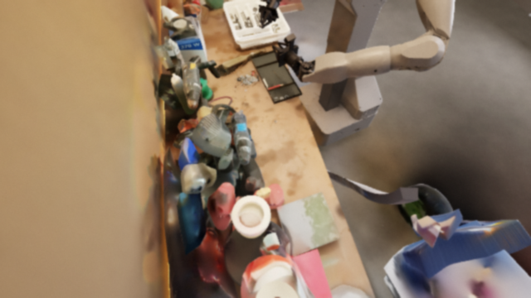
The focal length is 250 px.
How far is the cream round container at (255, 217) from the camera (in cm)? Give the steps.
Actual span ≈ 7.6 cm
Edges: (238, 215), (263, 215)
Apparent span = 263 − 238 = 25 px
Depth = focal length × actual span ÷ apparent span = 250 × 7.6 ÷ 25 = 76.0 cm
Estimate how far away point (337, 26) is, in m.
1.377
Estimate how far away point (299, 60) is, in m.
1.029
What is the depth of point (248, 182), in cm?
91.4
